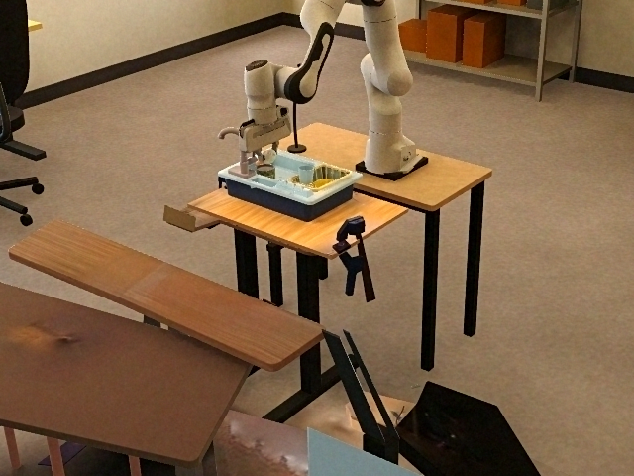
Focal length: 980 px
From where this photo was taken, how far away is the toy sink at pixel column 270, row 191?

From the lens, the toy sink at pixel column 270, row 191 is about 3.05 metres away.

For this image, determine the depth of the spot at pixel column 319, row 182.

From the lens, the spot at pixel column 319, row 182 is about 3.13 metres away.

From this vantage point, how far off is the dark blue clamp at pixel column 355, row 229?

The estimated depth of the dark blue clamp at pixel column 355, row 229 from the camera is 2.85 metres.

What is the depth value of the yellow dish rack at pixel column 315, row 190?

The distance from the camera to the yellow dish rack at pixel column 315, row 190 is 3.01 metres.

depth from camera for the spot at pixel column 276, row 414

In this image, the depth of the spot at pixel column 276, row 414 is roughly 3.21 metres.

